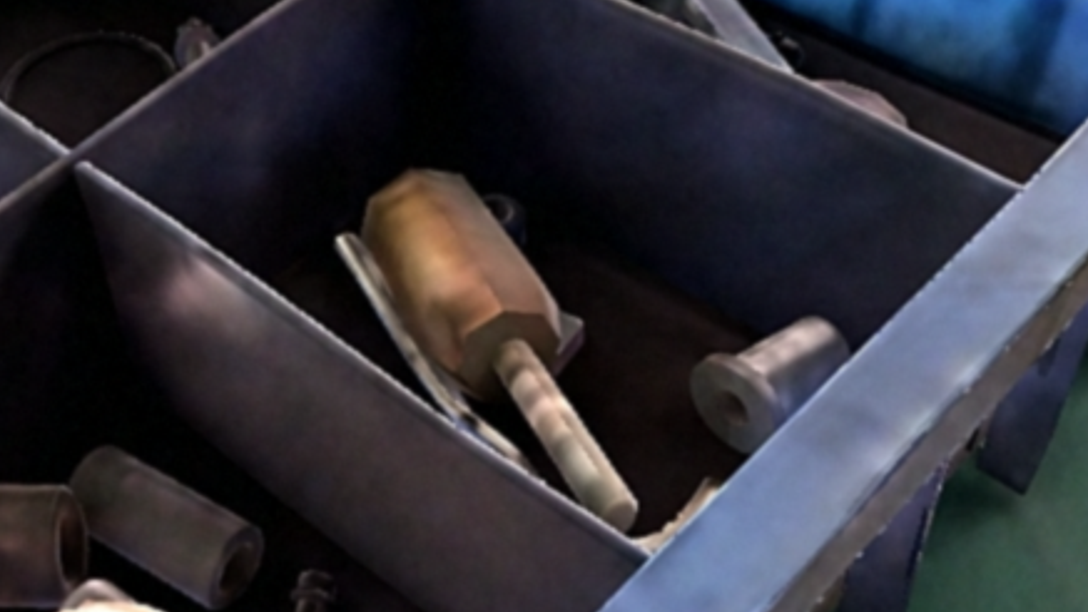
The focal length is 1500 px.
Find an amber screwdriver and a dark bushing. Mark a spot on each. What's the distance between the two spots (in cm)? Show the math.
Amber screwdriver: at (451, 267), depth ≈ 30.9 cm
Dark bushing: at (41, 558), depth ≈ 28.6 cm
Gap in the image plane ≈ 9.8 cm
Depth gap = 30.9 - 28.6 = 2.3 cm
Distance = sqrt(gap in the image plane^2 + depth gap^2) = sqrt(9.8^2 + 2.3^2) = 10.1 cm
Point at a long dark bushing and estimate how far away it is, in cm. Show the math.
Position in the image: (190, 531)
Edge pixels: (74, 472), (251, 579)
Size in pixels = sqrt((251 - 74)^2 + (579 - 472)^2) = 207 px
True size ≈ 4.2 cm
Distance from the camera = focal length * true size / size in pixels = 1500 * 4.2 / 207 = 30.4 cm
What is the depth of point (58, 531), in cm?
28.9
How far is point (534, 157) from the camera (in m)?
0.358
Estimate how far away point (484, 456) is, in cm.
23.7
